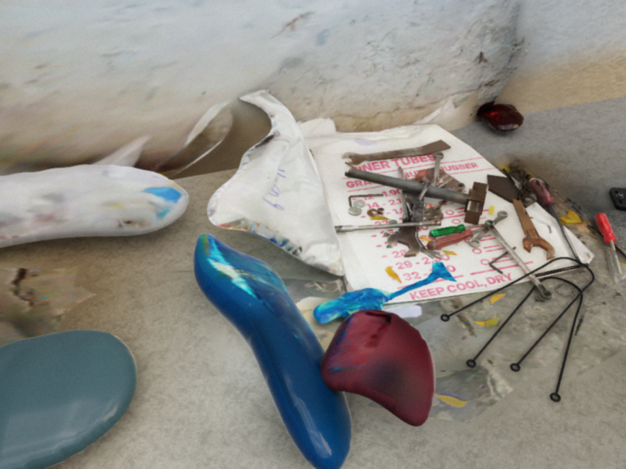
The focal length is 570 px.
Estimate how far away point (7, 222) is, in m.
1.091
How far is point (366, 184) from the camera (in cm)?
130.5
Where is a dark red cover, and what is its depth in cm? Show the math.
Position in the image: (367, 344)
Endpoints: (332, 337), (435, 384)
Size in the image = √((435 − 332)² + (384 − 337)²) = 113 px
Actual size ≈ 15.9 cm
Depth = focal length × actual size ÷ size in the image = 570 × 15.9 ÷ 113 = 80.2 cm
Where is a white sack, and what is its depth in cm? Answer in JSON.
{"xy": [275, 174], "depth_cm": 111.8}
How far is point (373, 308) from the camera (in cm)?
99.5
